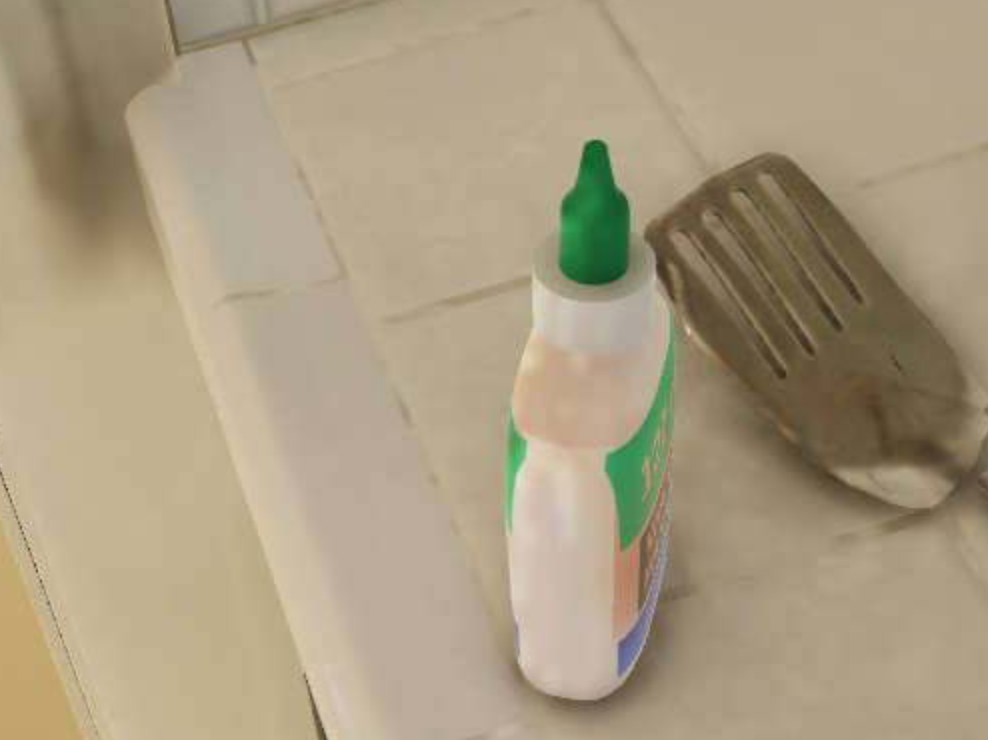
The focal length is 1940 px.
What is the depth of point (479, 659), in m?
0.459
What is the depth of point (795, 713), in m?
0.439
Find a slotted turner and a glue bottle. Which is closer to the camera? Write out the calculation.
Slotted turner: pixel (885, 403), depth ≈ 48.6 cm
Glue bottle: pixel (589, 447), depth ≈ 38.7 cm
Comparison: 38.7 < 48.6
Closer to the camera: glue bottle
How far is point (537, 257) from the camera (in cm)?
38.4
